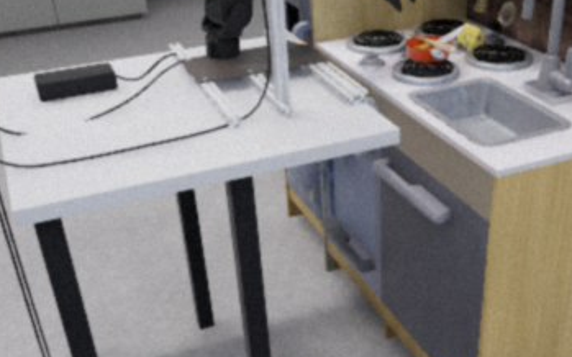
Q: nearer the camera? the point at (186, 207) or the point at (536, 254)
A: the point at (536, 254)
Q: nearer the camera? the cabinet door located at (436, 310) or the point at (89, 216)
A: the cabinet door located at (436, 310)
Q: nearer the camera? the point at (508, 15) or the power supply located at (45, 81)
A: the power supply located at (45, 81)
Q: nearer the camera? the point at (559, 271) or the point at (476, 38)
A: the point at (559, 271)
Q: Using depth, how far is the point at (89, 216) from the cabinet door located at (436, 310), in m?
A: 1.26 m
Q: How far is the point at (89, 67) from me, looking through this camera, in m?
A: 1.36 m
